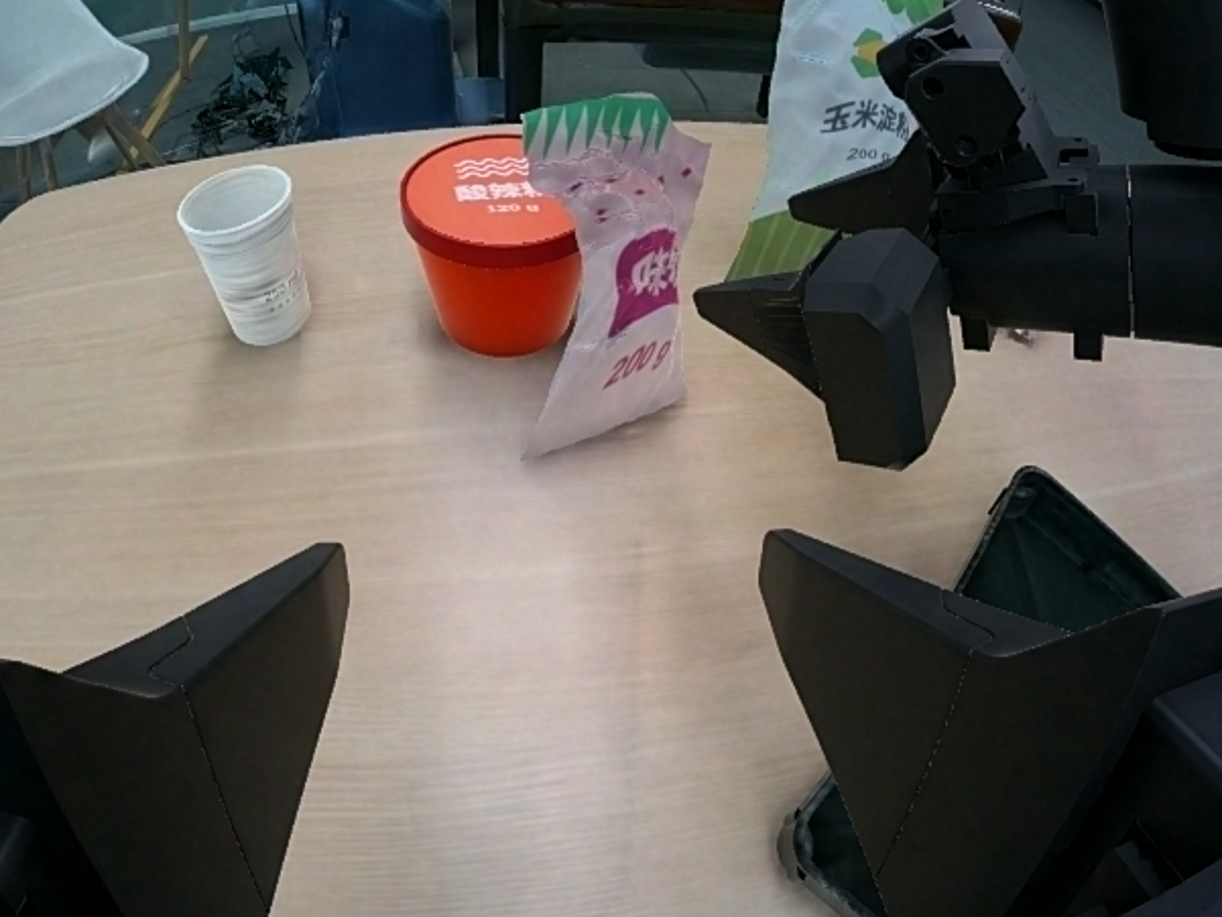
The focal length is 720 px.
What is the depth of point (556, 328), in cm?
43.9
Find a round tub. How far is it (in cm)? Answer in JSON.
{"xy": [503, 310], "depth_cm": 40.3}
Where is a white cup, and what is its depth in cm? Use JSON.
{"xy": [257, 285], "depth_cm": 41.1}
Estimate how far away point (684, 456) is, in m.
0.40
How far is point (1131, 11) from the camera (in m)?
0.11
